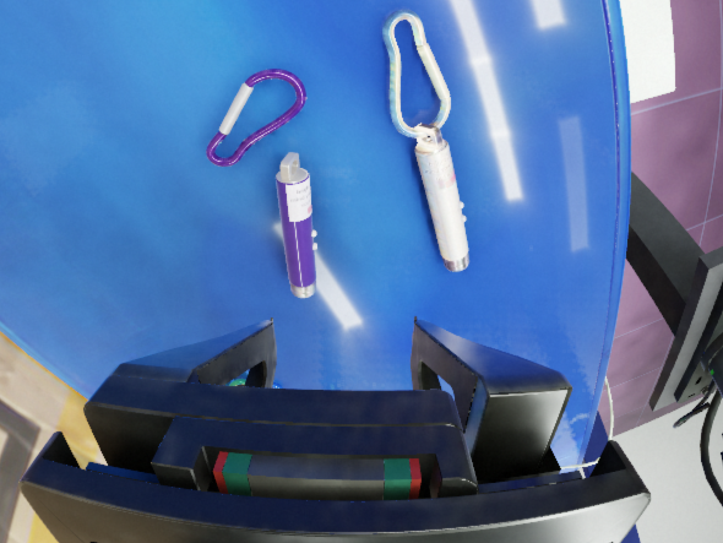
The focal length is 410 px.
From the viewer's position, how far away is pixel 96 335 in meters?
0.221

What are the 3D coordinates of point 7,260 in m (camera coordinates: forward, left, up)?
(0.175, 0.200, 0.007)

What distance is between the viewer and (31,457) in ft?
0.690

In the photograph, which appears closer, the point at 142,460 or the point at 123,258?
the point at 142,460

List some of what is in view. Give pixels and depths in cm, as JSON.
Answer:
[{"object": "white keychain flashlight", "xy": [451, 237], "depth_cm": 16.9}, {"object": "purple flashlight body tube", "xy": [299, 276], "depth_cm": 17.9}, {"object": "purple carabiner clip", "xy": [213, 144], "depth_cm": 14.3}]

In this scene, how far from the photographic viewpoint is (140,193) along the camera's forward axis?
0.158 m

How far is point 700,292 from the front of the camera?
0.700 ft

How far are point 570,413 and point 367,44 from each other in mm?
352

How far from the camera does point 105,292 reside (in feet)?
0.644

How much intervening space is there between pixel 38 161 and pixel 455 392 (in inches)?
7.37

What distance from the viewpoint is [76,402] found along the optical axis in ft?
0.885

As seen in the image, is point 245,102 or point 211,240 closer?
point 245,102

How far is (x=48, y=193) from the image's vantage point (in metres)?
0.151

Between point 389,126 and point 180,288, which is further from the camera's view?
point 180,288

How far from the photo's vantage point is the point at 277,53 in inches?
4.92

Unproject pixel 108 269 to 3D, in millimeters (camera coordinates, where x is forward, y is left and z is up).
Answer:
(185, 130, 1)

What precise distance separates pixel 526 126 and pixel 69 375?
0.335 m

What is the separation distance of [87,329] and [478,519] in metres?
0.253
